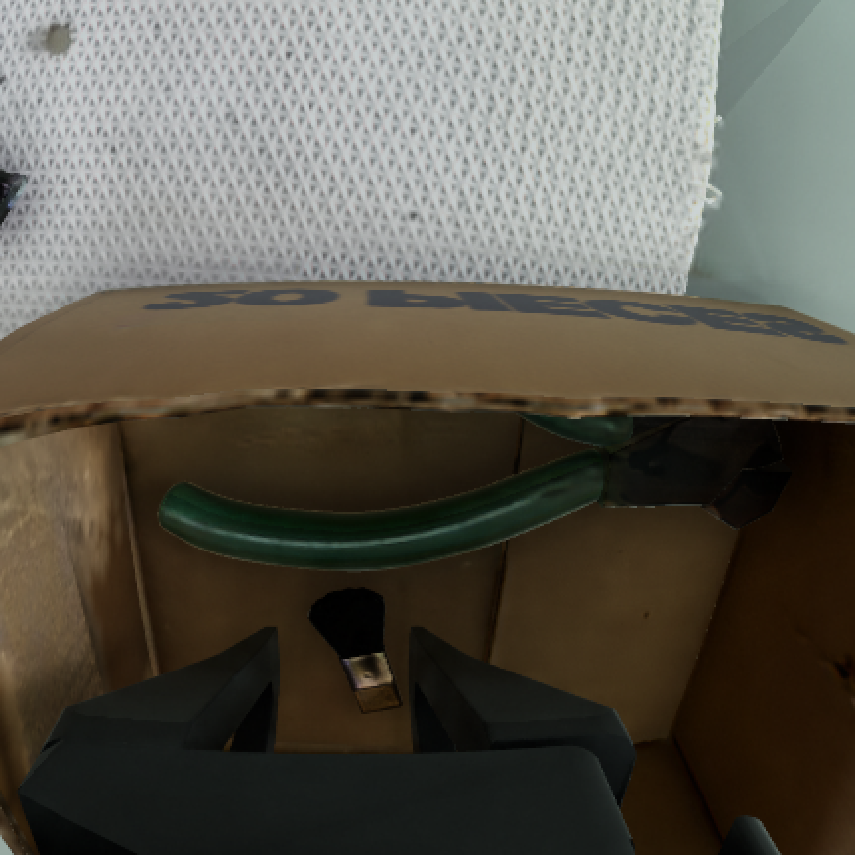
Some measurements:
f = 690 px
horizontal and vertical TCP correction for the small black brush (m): right by 0.002, up by 0.000
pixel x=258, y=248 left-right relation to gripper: left
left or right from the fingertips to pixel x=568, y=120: right
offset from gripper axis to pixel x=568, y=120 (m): right by 0.048, up by 0.119
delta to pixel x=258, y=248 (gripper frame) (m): left by 0.018, up by 0.090, forward by 0.015
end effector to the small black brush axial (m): 0.012
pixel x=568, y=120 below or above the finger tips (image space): above
